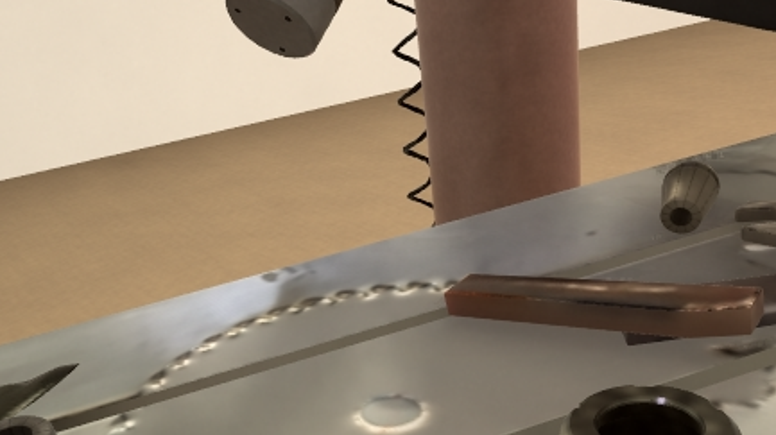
<question>width of the small collet at x=689, y=185? Say it as you would aloud.</question>
<answer>twenty-three millimetres</answer>
<question>Please, the length of the reddish-brown bar at x=613, y=310? Say it as you would aloud.</question>
<answer>one hundred seven millimetres</answer>
<question>Tell me how far it is between the reddish-brown bar at x=613, y=310 and the small collet at x=689, y=185. Say it as you would aloud.</question>
<answer>one hundred nine millimetres</answer>
<question>Estimate the camera's range to the reddish-brown bar at x=613, y=310. Say it as you would aloud.</question>
<answer>three hundred eighteen millimetres</answer>
<question>camera to the small collet at x=689, y=185 distance pls
Say it as you would aloud.</question>
<answer>three hundred ninety-three millimetres</answer>
